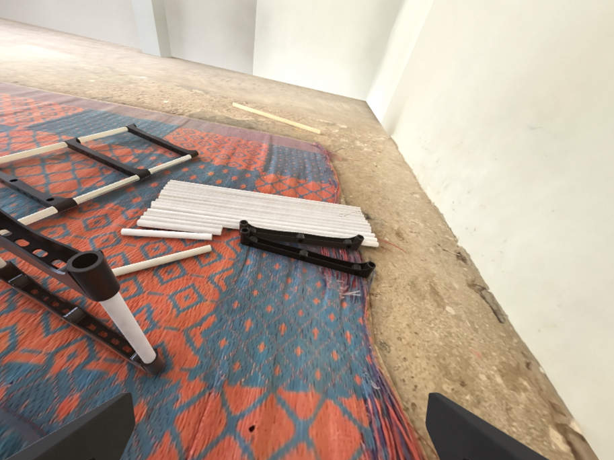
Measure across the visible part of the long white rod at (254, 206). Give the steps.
True size ≈ 57.5 cm
Opposite edges: (159, 193), (367, 222)
Size in the image = √((367 - 159)² + (222 - 193)²) = 210 px
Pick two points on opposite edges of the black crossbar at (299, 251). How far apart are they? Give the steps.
True size ≈ 29.2 cm
Opposite edges: (240, 235), (372, 271)
Size in the image = √((372 - 240)² + (271 - 235)²) = 137 px
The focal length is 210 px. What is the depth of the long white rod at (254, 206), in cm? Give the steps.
Depth = focal length × true size / size in the image = 210 × 57.5 / 210 = 57.5 cm
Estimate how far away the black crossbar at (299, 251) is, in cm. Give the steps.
Depth = focal length × true size / size in the image = 210 × 29.2 / 137 = 44.8 cm
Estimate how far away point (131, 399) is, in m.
0.070
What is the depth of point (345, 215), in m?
0.616
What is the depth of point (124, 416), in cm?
6.7
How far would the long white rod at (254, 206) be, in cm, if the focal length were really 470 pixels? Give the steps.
Depth = focal length × true size / size in the image = 470 × 57.5 / 210 = 128.7 cm
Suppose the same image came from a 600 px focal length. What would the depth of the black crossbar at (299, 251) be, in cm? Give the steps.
Depth = focal length × true size / size in the image = 600 × 29.2 / 137 = 127.9 cm
